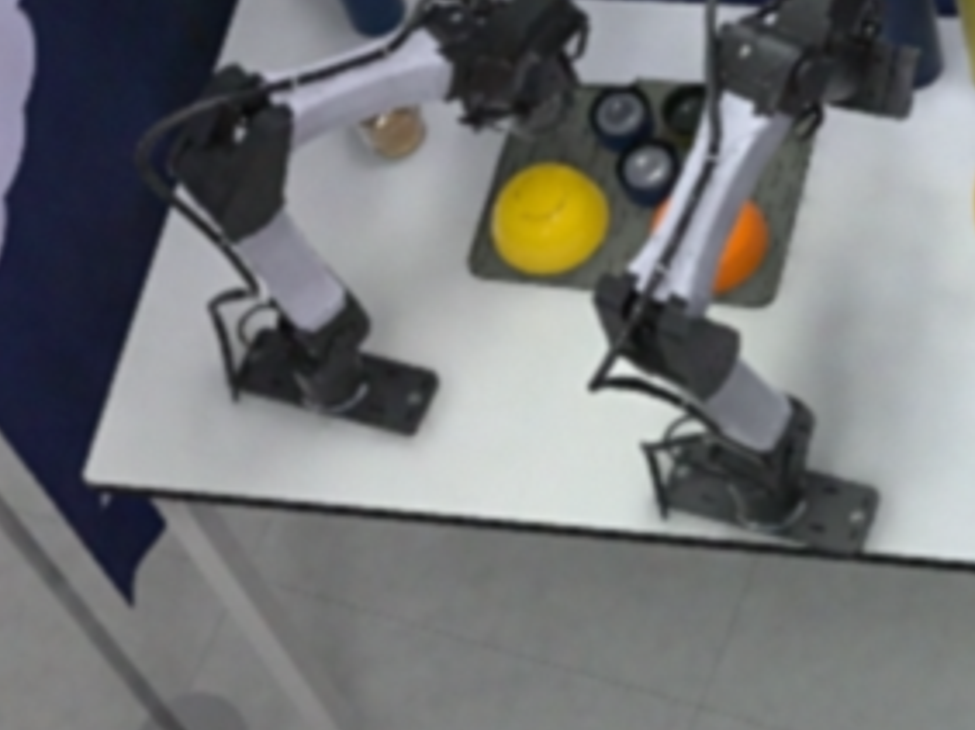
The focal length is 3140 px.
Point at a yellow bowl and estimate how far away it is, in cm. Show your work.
Location: (561, 233)
Opposite edges: (495, 217), (607, 217)
Apparent size = 607 − 495 = 112 px
Physical size ≈ 11.1 cm
Distance = focal length × physical size / apparent size = 3140 × 11.1 / 112 = 311.2 cm
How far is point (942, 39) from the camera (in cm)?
323.5
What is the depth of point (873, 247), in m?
3.099
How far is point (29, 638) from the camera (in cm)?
378.8
